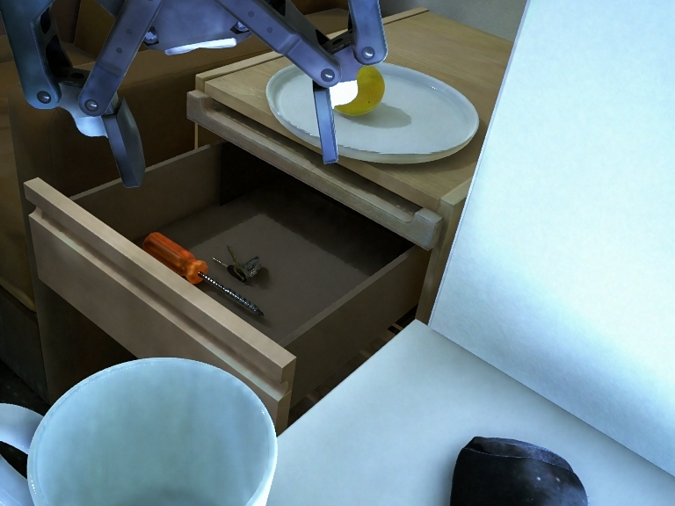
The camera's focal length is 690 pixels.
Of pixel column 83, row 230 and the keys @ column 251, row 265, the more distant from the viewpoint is the keys @ column 251, row 265.
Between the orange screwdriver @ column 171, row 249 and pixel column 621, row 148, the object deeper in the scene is the orange screwdriver @ column 171, row 249.
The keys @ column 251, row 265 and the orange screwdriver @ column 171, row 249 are 0.098 m apart.
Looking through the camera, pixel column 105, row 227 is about 0.709 m away.
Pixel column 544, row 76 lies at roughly 0.371 m from the camera.
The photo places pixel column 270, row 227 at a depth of 0.950 m.
